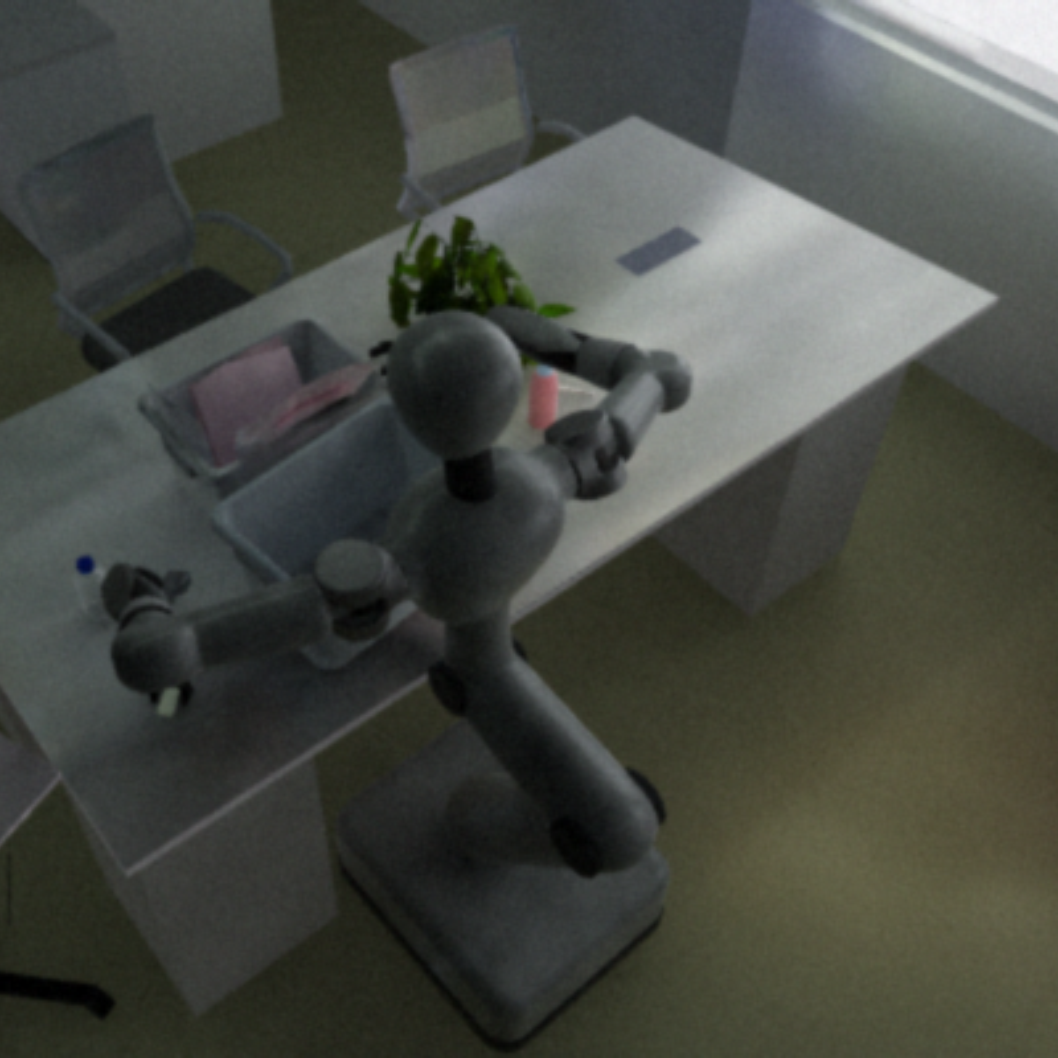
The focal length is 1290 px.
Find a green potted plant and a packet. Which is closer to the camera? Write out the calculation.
Green potted plant: at (440, 284), depth ~ 277.1 cm
Packet: at (350, 382), depth ~ 245.1 cm
Depths: 245.1 < 277.1
Closer to the camera: packet
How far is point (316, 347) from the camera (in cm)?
266.6
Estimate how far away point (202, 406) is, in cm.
255.2
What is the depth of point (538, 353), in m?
2.380
